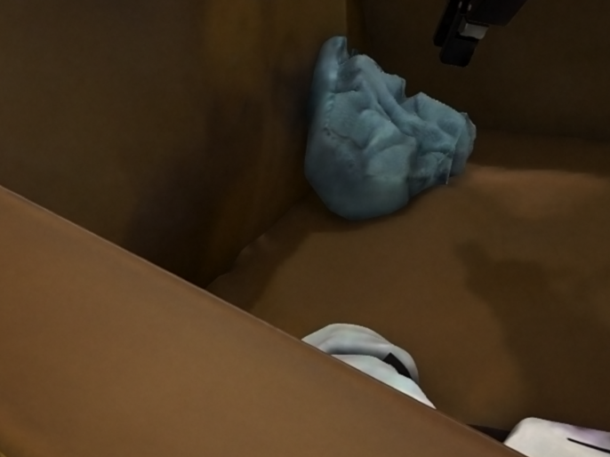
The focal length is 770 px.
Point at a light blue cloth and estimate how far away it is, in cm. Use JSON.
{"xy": [350, 101], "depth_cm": 65.2}
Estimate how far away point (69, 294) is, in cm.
28.6
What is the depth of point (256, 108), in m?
0.614
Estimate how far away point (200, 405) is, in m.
0.243
